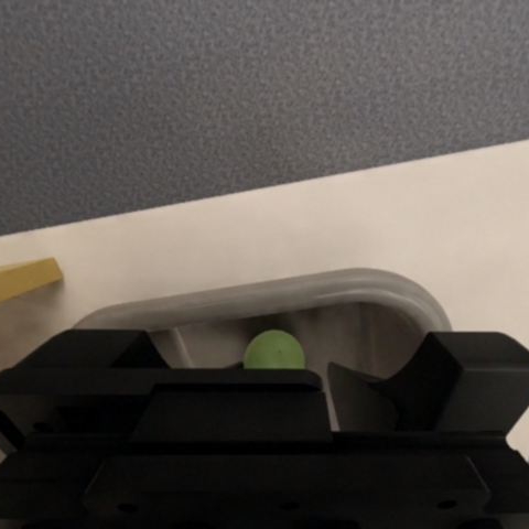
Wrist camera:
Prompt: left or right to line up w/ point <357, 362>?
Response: right

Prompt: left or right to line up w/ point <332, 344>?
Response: right

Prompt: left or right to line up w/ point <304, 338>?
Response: right

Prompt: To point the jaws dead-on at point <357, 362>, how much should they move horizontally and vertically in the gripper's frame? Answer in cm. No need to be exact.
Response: 6 right and 2 down

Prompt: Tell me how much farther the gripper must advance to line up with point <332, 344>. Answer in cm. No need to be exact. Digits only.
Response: 2

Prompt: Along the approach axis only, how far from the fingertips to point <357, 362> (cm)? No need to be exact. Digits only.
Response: 2

